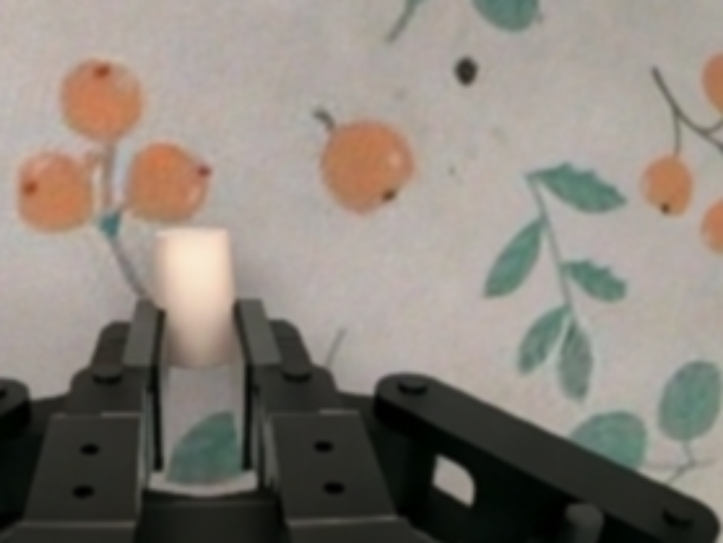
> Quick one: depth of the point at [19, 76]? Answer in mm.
roughly 167 millimetres
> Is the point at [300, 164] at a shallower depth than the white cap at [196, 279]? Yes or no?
no
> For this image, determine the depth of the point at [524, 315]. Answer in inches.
roughly 8.4 inches
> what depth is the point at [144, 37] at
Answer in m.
roughly 0.174 metres
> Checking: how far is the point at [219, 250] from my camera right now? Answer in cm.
roughly 14.4 centimetres
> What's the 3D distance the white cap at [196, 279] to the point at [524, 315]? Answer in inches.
roughly 4.4 inches
